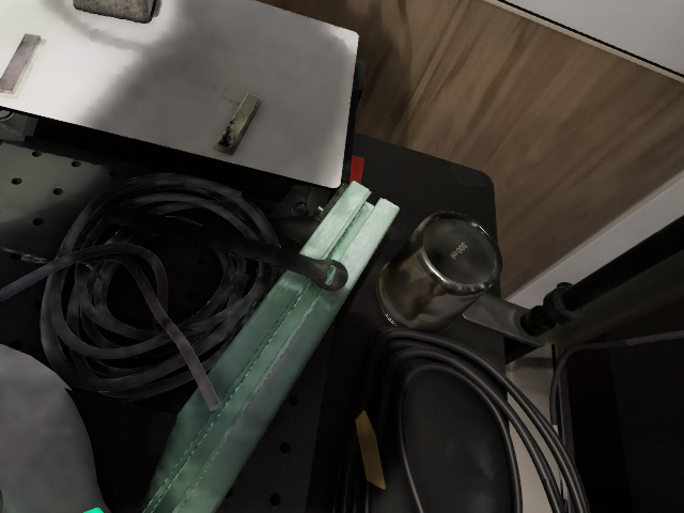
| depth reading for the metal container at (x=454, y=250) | 26.8 centimetres |
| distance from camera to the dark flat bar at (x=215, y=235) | 25.3 centimetres |
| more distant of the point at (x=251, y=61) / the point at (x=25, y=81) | The point at (x=251, y=61) |
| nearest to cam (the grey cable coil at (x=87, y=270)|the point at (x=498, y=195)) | The grey cable coil at (x=87, y=270) |
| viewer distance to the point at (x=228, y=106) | 29.5 centimetres |
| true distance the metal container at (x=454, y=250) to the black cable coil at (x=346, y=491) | 15.1 centimetres |
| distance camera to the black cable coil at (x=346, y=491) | 23.3 centimetres |
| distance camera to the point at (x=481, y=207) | 39.2 centimetres |
